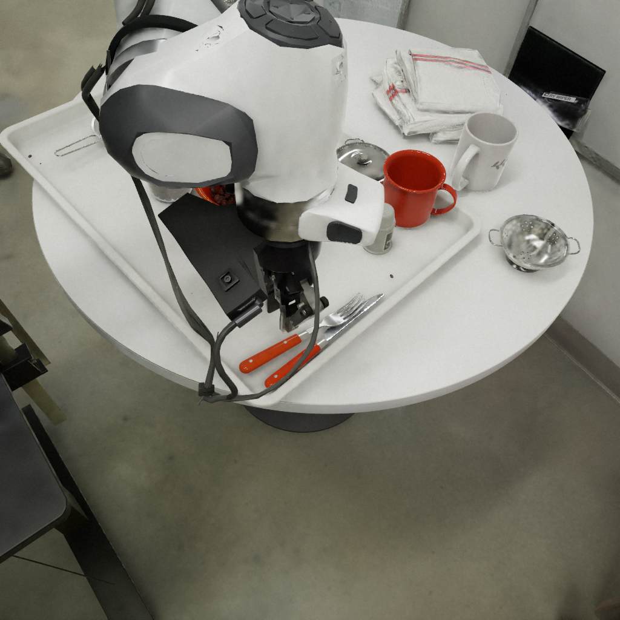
Let me check the distance from the red handled fork at pixel x=257, y=358 to the red mug at pixel x=419, y=180. Measure in m. Tell me briefly.
Just about 0.388 m.

Say which is more distant from the camera: the towel at pixel x=427, y=84 or the red handled fork at pixel x=257, y=358. Tell me briefly.
The towel is more distant.

Camera-to-white mug at pixel x=488, y=151 range? Measure in m. Tell me briefly.
Roughly 0.823 m from the viewpoint.

How far does the point at x=382, y=498 lie from the point of view of this shot? Measure in m. Tell me briefly.
Depth: 1.320 m.

Estimate how far from the lens the steel colander at pixel x=521, y=243 is. Measure in m. Tell me briefly.
0.822 m or so.

